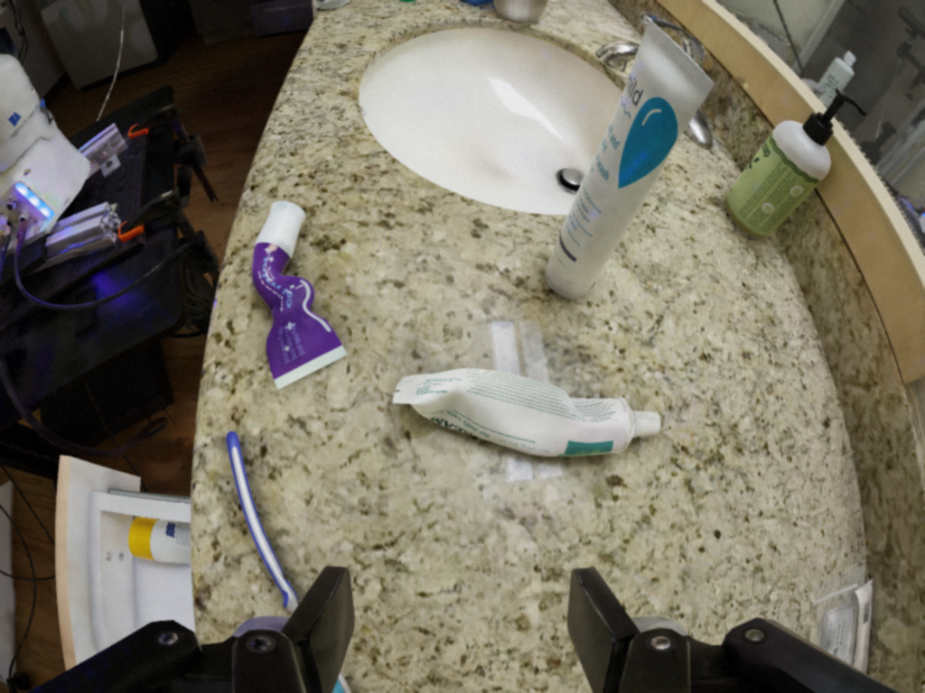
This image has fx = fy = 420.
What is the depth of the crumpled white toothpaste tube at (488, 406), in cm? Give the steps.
Real size ~ 14.2 cm
Endpoints: (396, 386), (632, 438)
Size in the image = sqrt((632 - 396)**2 + (438 - 386)**2) = 242 px
Depth = focal length * real size / size in the image = 420 * 14.2 / 242 = 24.6 cm
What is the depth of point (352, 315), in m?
0.282
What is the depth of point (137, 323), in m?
0.381
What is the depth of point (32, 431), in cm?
75.1
